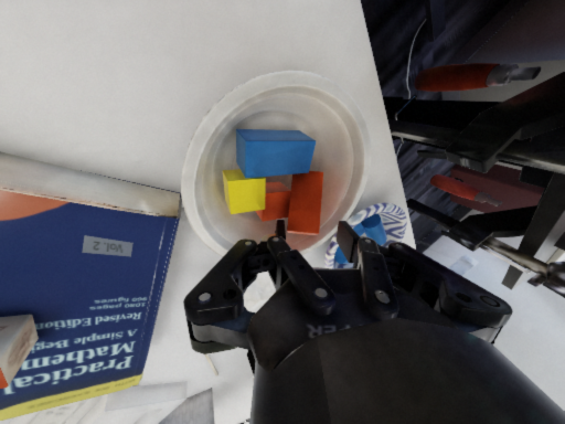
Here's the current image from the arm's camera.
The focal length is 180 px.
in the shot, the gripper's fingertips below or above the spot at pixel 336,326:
above
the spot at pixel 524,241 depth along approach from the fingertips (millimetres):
39
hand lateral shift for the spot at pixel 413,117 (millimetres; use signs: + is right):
210
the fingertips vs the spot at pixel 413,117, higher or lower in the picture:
lower
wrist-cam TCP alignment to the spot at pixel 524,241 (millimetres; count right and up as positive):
(279, -39)
